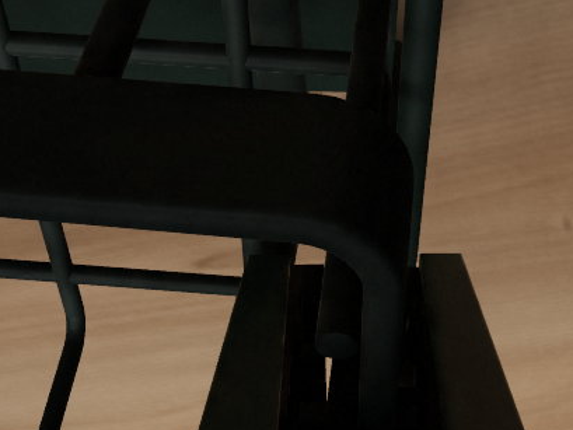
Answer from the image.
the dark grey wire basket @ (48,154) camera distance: 6 cm.
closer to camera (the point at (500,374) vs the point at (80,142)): The point at (80,142).
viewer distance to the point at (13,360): 28 cm.
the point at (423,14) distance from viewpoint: 13 cm.
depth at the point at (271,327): 9 cm.
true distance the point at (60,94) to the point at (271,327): 4 cm.
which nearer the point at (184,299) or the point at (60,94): The point at (60,94).
